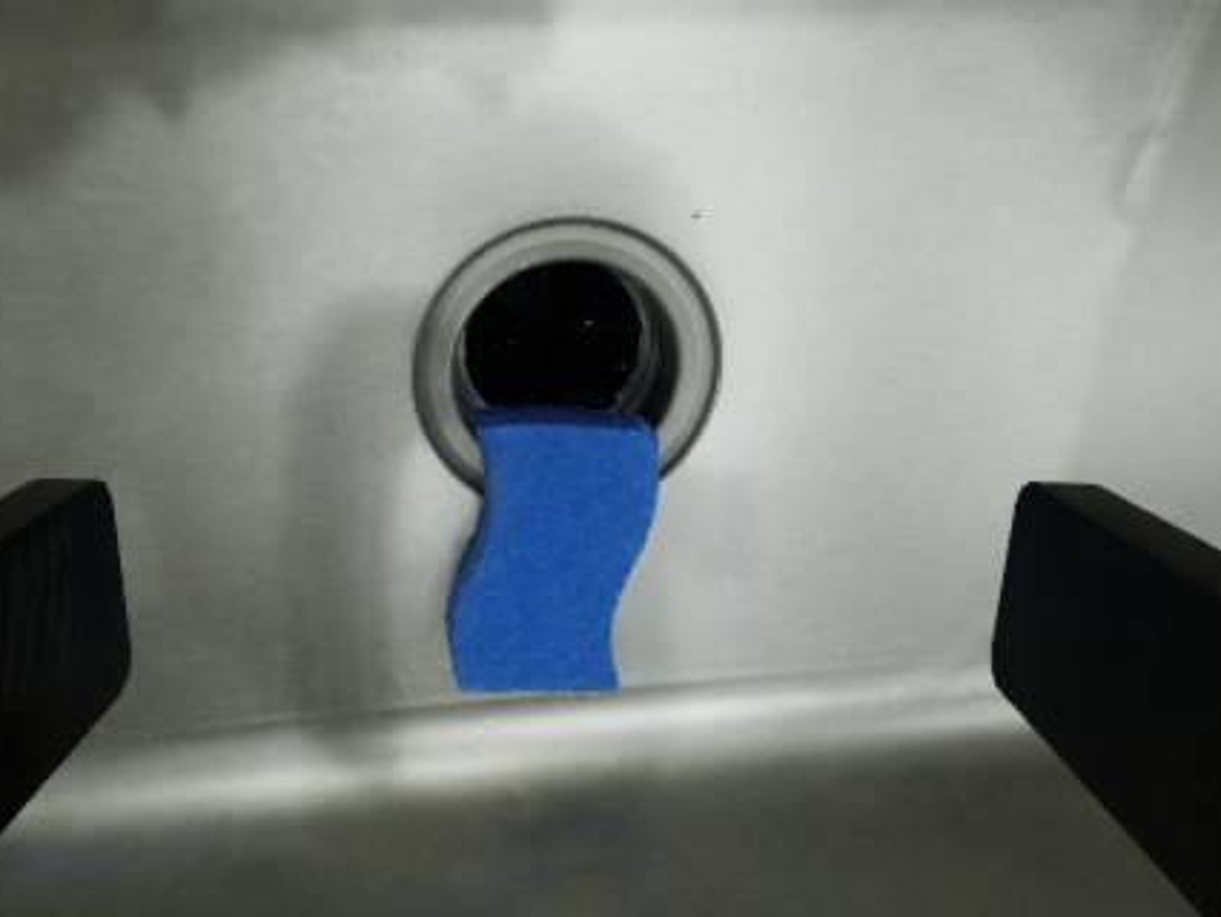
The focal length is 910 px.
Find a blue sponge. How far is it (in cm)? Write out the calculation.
Location: (543, 608)
Opposite edges: (536, 690), (568, 406)
Span in pixels = sqrt((568 - 536)^2 + (690 - 406)^2) = 286 px
True span ≈ 11.5 cm
Distance = focal length * true span / span in pixels = 910 * 11.5 / 286 = 36.6 cm
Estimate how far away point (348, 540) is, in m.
0.363
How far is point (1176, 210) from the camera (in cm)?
34.1
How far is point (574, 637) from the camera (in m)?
0.361
